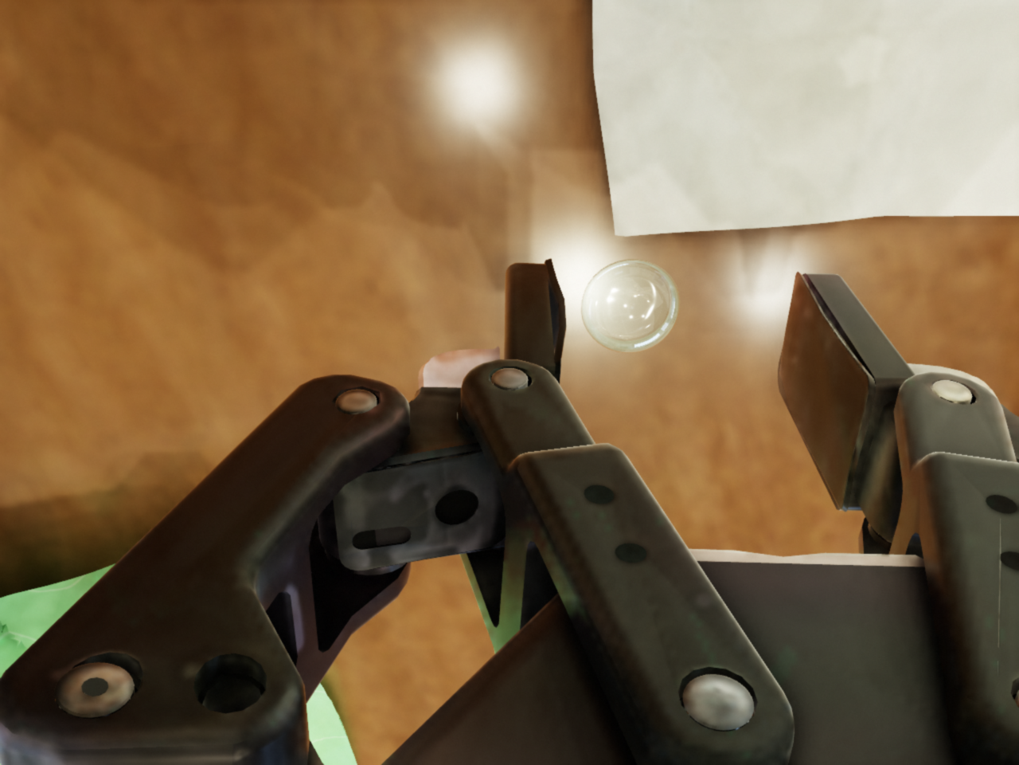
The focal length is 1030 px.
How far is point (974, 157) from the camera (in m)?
0.18
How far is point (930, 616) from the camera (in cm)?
9.5
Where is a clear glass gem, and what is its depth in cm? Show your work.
Pixel: (624, 291)
Endpoints: (595, 341), (665, 271)
Apparent size = √((665 − 595)² + (341 − 271)²) = 99 px
Actual size ≈ 1.8 cm
Distance from the camera = focal length × actual size / apparent size = 1030 × 1.8 / 99 = 18.7 cm
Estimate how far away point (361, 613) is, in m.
0.12
